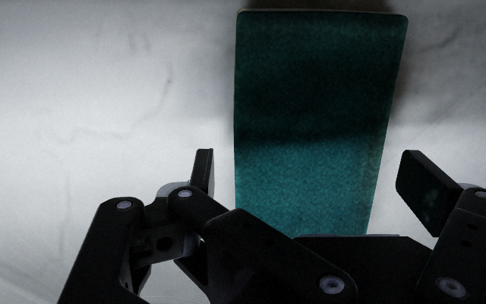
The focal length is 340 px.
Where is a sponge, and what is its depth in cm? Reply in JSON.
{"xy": [300, 121], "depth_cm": 15.4}
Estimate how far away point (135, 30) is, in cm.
15.5
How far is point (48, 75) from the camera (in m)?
0.16
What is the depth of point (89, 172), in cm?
18.6
